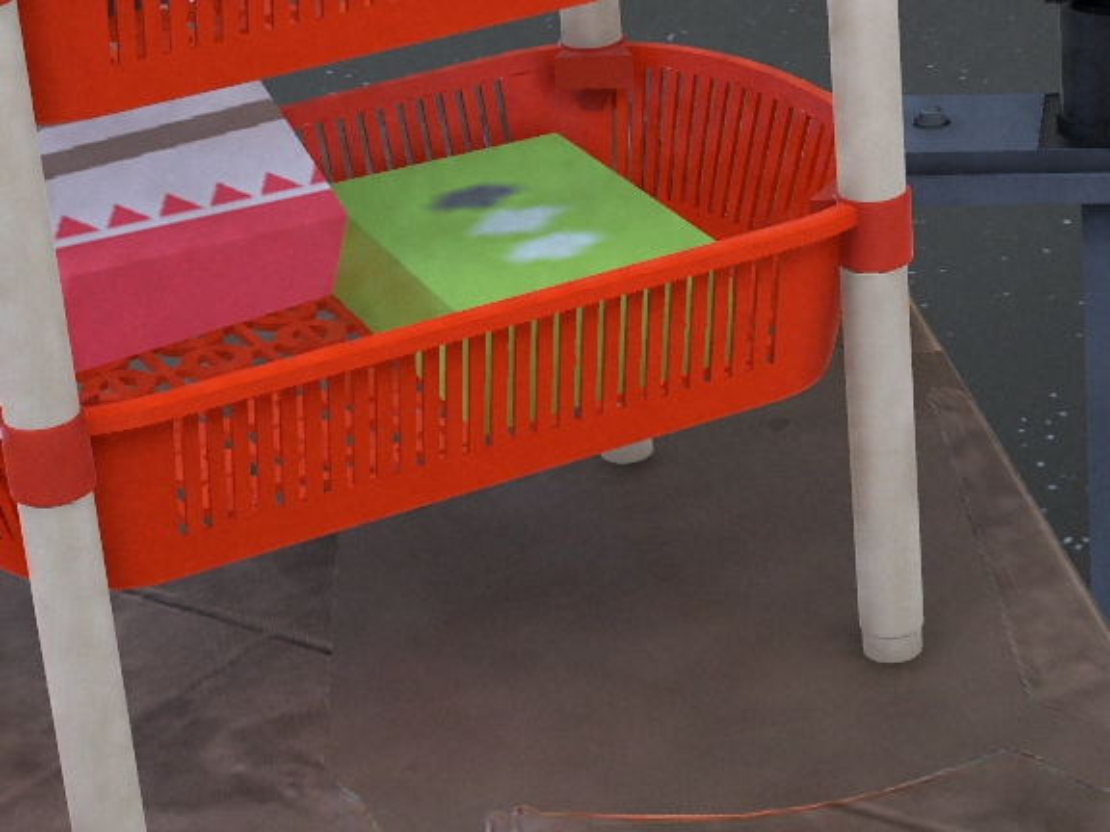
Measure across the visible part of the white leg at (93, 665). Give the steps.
Real size ≈ 2.0 cm
Edges: (46, 673), (119, 661)
Apparent size = √((119 − 46)² + (673 − 661)²) = 74 px
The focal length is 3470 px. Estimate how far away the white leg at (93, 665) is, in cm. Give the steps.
Distance = focal length × real size ÷ apparent size = 3470 × 2.0 ÷ 74 = 93.8 cm
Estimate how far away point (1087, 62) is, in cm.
147.7
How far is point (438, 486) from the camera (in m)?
1.03
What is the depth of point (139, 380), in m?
1.12
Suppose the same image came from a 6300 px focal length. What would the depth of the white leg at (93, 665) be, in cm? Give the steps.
Distance = focal length × real size ÷ apparent size = 6300 × 2.0 ÷ 74 = 170.3 cm
